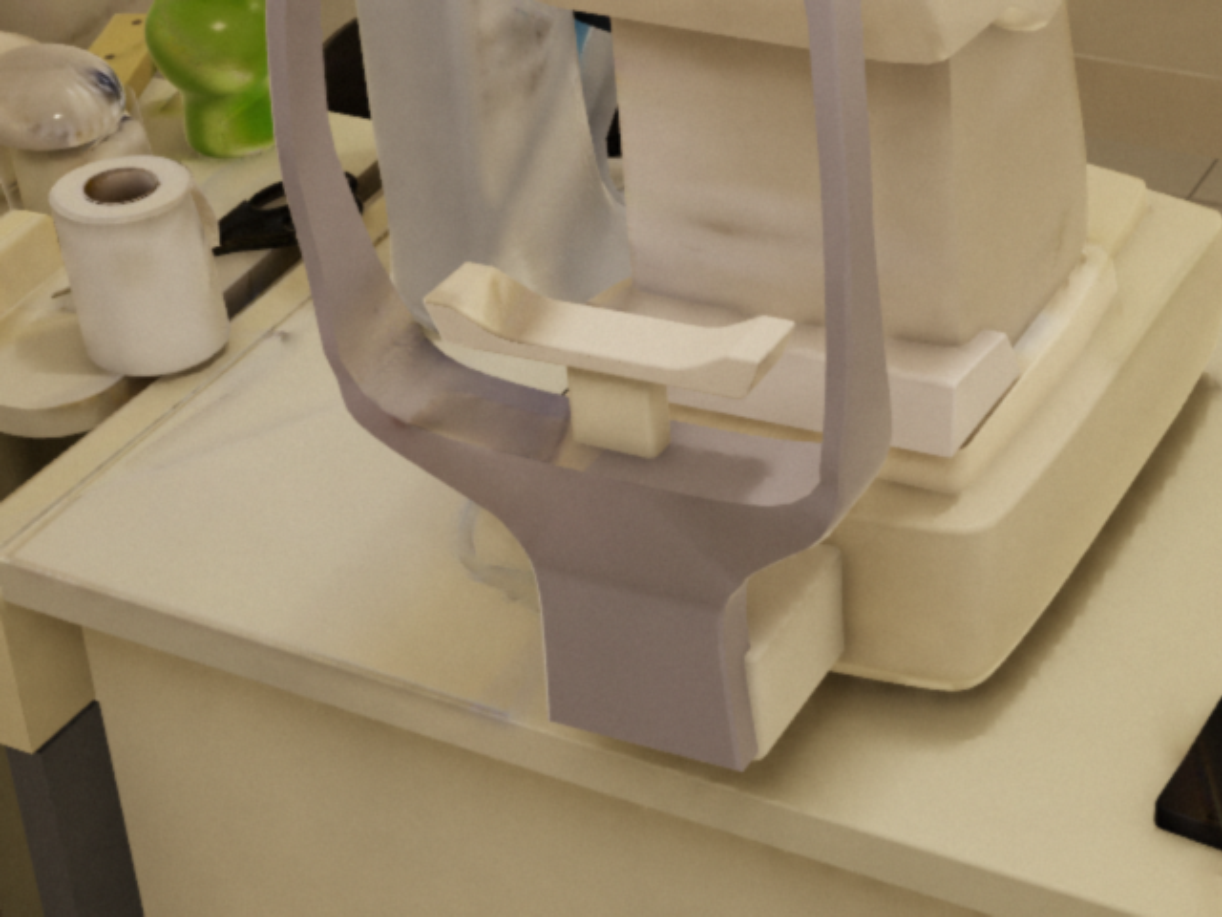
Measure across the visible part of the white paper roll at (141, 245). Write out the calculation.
True size ≈ 12.4 cm
Edge pixels: (119, 157), (173, 372)
Size in pixels = √((173 - 119)² + (372 - 157)²) = 222 px
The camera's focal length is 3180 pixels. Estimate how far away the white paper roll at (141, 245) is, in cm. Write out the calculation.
Depth = focal length · true size / size in pixels = 3180 · 12.4 / 222 = 177.6 cm
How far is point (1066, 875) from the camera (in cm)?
139.4
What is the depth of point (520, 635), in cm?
156.5
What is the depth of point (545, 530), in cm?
136.0
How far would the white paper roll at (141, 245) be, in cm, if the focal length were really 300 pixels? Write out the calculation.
Depth = focal length · true size / size in pixels = 300 · 12.4 / 222 = 16.8 cm
